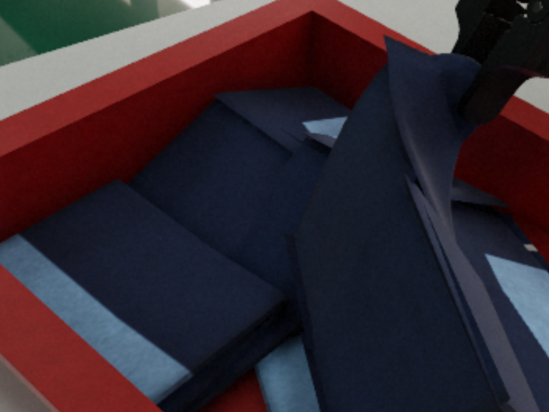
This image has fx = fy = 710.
How distant is the trousers at (x=226, y=259) from the surface at (x=168, y=135)? Roughly is fine.
9 cm.
Please determine how far apart the surface at (x=412, y=237) and the surface at (x=188, y=292) are. Roughly is fine.
15 cm.
please estimate depth for the trousers at (x=226, y=259)
Roughly is fine.
35 cm.
Estimate depth: the surface at (x=160, y=318). Roughly is fine.
32 cm.
ok so the surface at (x=312, y=148) and the surface at (x=327, y=312), which one is further away from the camera in this shot
The surface at (x=312, y=148).
What's the depth to the surface at (x=188, y=292)? Roughly is fine.
33 cm.
Where along the depth axis is the surface at (x=412, y=237), counting from the camera? Roughly is fine.
21 cm.
If I'm looking through this camera, how far away is the surface at (x=168, y=135)? Roughly is fine.
40 cm.
